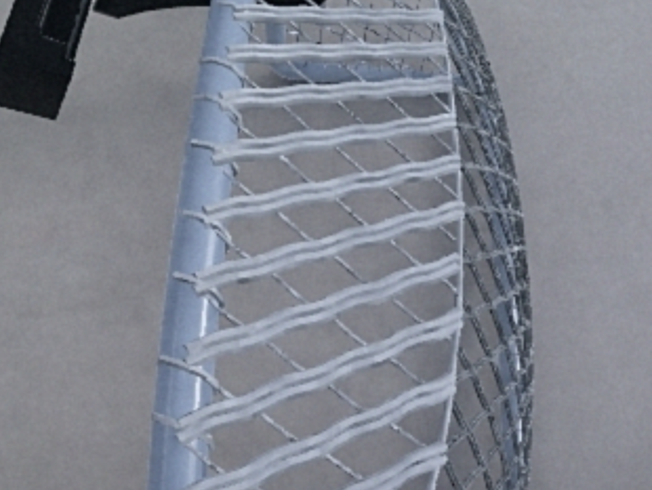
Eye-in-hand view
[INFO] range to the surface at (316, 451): 78 mm
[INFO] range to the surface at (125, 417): 196 mm
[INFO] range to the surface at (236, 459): 192 mm
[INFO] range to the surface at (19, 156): 235 mm
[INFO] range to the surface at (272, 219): 225 mm
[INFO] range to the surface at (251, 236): 223 mm
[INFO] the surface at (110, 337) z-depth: 207 mm
